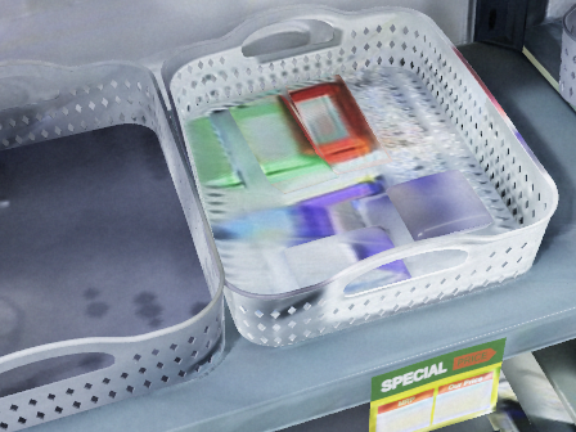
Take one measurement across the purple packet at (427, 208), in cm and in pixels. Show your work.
Physical size ≈ 6.7 cm
Endpoints: (399, 215), (478, 196)
Size in the image = √((478 − 399)² + (215 − 196)²) = 81 px
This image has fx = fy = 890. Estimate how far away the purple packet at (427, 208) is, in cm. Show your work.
Distance from the camera = focal length × physical size / size in the image = 890 × 6.7 / 81 = 73.6 cm
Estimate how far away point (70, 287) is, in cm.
70.6
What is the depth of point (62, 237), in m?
0.747
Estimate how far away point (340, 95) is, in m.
0.871
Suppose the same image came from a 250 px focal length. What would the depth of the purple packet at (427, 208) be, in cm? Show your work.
Distance from the camera = focal length × physical size / size in the image = 250 × 6.7 / 81 = 20.7 cm
